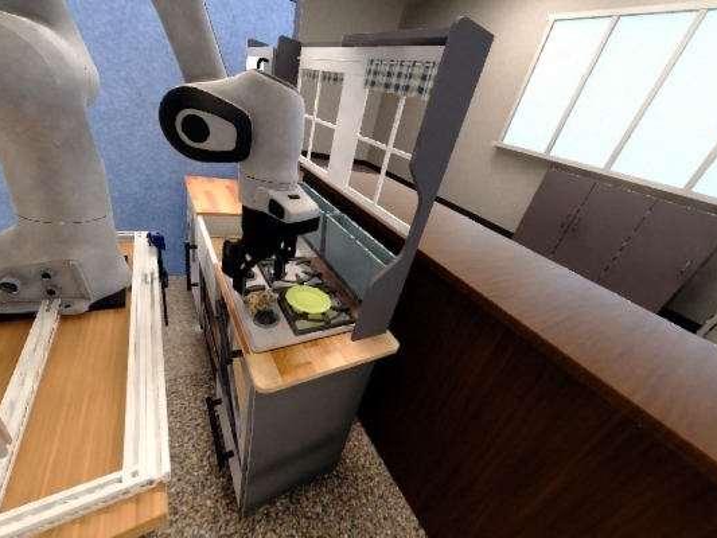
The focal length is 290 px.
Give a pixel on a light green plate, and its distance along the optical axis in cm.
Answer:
(310, 295), 61.6 cm

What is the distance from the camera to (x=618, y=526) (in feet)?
1.39

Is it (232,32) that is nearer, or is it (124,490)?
(124,490)

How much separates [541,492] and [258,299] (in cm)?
62.0

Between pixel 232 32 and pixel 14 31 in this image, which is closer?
pixel 14 31

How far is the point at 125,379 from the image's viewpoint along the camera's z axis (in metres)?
0.41

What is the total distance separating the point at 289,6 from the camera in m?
1.11

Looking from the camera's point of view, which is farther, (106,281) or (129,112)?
(129,112)

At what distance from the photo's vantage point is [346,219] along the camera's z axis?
2.317 feet

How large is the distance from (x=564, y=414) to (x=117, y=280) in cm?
80.5

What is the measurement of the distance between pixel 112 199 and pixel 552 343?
1.49 meters

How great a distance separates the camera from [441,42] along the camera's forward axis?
42.9 cm

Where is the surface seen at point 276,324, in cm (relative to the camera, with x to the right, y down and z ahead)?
(-15.3, 10.5, 55.0)

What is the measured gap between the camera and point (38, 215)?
0.43 meters

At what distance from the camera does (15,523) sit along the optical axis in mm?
257

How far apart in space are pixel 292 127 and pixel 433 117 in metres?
0.19

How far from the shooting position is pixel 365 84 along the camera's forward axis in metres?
0.59

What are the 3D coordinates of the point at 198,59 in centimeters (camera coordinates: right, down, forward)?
(-23.0, -30.2, 42.4)

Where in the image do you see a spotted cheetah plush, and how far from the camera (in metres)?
(260, 304), 0.557 metres
